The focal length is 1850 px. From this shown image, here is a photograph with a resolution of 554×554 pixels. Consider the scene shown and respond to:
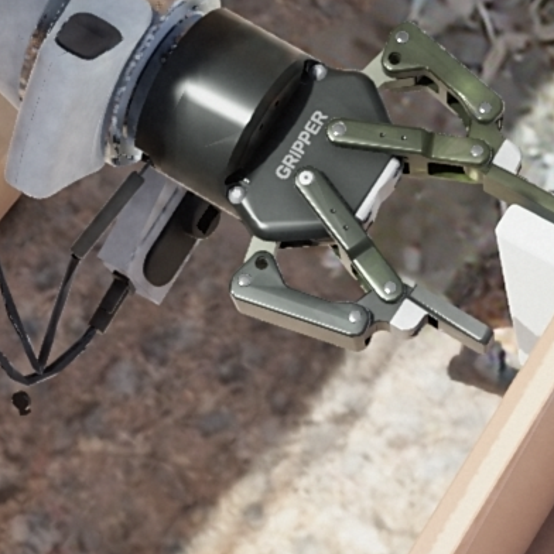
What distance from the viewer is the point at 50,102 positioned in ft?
2.357

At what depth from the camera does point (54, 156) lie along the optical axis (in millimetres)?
733

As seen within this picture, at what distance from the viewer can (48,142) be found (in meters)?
0.727

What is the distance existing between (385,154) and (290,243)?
5.4 cm

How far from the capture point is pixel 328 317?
74.5cm

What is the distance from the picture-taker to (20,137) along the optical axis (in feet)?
2.398

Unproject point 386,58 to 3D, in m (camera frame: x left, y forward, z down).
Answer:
(-0.046, 0.773, -0.091)

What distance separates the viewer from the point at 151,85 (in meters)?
0.758

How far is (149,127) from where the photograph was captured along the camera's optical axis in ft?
2.508

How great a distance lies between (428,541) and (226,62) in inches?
8.25

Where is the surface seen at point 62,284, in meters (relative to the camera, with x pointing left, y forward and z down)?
(0.092, 0.796, 0.003)

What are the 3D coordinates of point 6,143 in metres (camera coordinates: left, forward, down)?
(0.144, 0.982, -0.071)

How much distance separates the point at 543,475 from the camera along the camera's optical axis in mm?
831

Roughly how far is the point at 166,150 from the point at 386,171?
0.301ft

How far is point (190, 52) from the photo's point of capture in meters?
0.757

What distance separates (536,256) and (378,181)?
0.072 m
